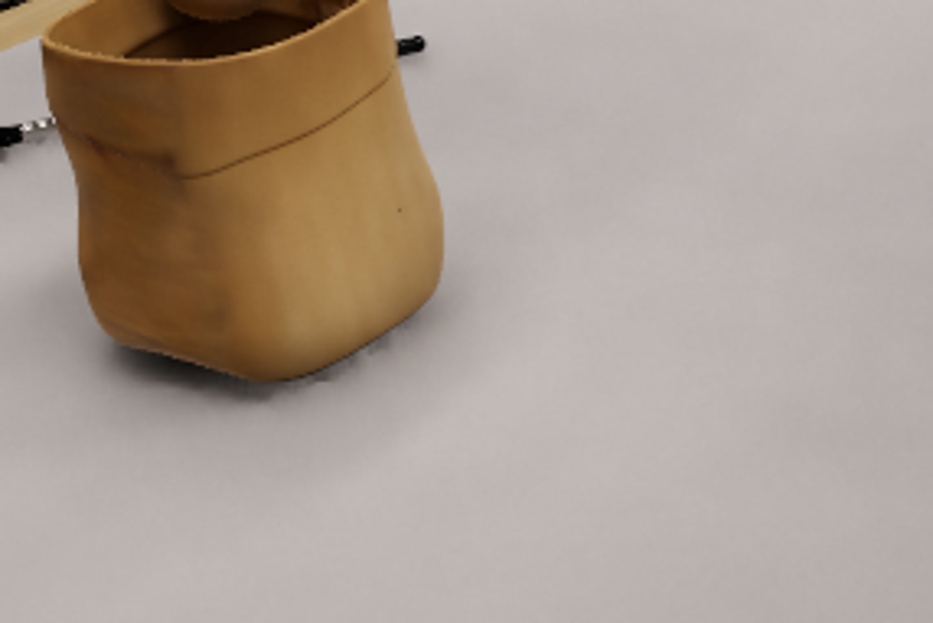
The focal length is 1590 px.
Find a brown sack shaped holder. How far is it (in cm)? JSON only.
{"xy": [278, 226], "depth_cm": 32.8}
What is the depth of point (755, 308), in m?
0.360
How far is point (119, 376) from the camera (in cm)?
35.6
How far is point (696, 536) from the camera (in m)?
0.288
